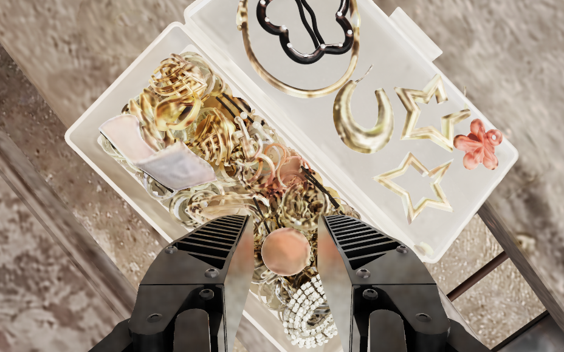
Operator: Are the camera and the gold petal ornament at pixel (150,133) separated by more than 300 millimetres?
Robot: Nope
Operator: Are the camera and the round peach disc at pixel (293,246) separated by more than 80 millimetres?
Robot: Yep
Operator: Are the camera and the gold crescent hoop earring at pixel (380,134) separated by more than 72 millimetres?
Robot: Yep
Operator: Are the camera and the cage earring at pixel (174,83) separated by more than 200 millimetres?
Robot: Nope
